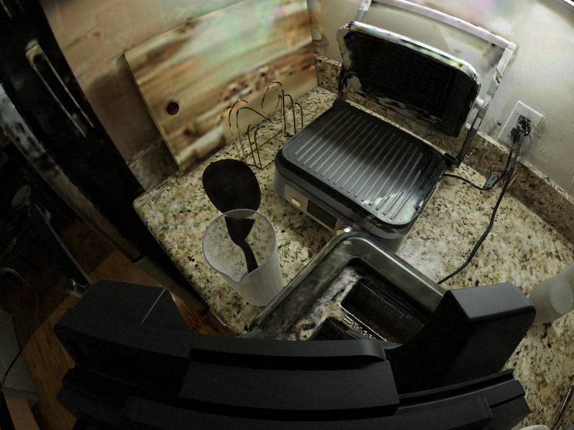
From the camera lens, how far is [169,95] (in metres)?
0.494

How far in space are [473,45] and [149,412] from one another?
0.648 m

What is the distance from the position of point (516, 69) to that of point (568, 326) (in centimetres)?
55.3

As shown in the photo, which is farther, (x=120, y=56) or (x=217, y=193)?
(x=120, y=56)

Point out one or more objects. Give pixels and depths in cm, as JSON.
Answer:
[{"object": "countertop grill", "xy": [386, 165], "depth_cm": 49.1}, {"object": "clear bottle", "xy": [572, 283], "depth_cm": 25.7}, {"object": "fridge door", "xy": [18, 132], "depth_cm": 32.3}]

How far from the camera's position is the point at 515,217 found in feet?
1.631

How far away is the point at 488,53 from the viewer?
0.382m

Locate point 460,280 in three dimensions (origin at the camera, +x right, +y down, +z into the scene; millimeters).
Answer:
(326, 126, 444)

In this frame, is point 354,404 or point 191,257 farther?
point 191,257

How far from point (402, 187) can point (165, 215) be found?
487mm

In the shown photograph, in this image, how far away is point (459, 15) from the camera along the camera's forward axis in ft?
1.219

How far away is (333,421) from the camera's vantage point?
0.026 m

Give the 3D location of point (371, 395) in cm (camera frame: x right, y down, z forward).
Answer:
(1.1, 2.4, 3.0)

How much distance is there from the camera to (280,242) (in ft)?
1.710

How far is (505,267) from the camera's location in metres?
0.441

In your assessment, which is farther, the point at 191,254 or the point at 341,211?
the point at 191,254

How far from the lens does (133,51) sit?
0.389 m

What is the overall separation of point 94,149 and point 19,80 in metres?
0.227
